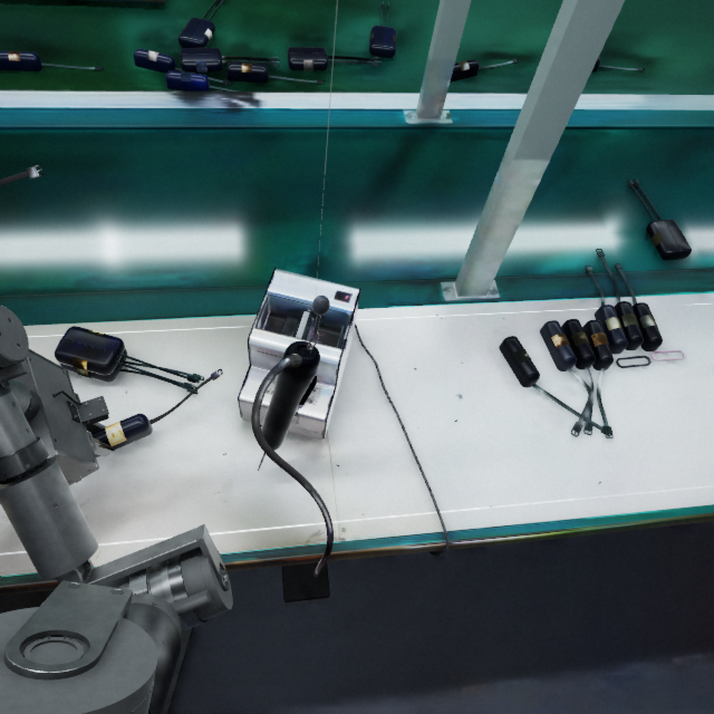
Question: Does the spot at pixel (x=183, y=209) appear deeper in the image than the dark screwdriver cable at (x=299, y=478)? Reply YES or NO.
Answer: YES.

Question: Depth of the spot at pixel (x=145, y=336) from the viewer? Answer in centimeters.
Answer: 98.7

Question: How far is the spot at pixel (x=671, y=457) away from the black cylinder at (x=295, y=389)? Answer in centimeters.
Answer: 64.0

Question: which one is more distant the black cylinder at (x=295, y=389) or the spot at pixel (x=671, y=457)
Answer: spot at pixel (x=671, y=457)

